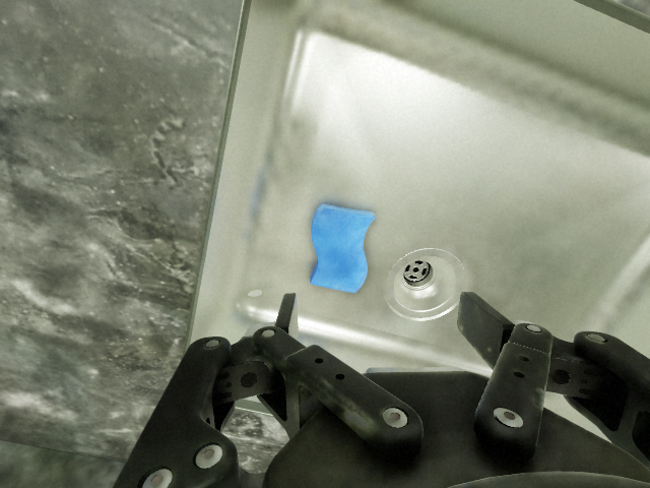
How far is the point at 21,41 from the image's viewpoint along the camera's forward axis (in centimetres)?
18.0

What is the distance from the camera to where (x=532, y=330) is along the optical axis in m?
0.110

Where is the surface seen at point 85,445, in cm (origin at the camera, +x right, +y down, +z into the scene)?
(-25.7, 21.7, 32.0)

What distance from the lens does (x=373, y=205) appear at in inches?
14.67

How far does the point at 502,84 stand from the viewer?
12.41 inches

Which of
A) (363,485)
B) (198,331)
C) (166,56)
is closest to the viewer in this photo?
(363,485)

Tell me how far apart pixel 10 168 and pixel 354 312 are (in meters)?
0.377

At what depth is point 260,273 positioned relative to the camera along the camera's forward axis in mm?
403

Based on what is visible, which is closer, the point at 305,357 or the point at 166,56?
the point at 305,357

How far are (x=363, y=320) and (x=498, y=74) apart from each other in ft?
1.106

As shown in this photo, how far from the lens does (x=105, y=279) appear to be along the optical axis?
24.3cm

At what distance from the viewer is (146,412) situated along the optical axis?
302 mm

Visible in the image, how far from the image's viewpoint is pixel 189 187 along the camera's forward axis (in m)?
0.215

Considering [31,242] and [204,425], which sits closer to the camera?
[204,425]

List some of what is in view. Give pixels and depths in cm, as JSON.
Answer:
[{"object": "blue sponge", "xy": [350, 273], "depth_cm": 38.7}]

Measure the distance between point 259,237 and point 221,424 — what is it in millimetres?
295

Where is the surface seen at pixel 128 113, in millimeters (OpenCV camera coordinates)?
(-129, -86, 196)

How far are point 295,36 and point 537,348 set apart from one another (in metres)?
0.324
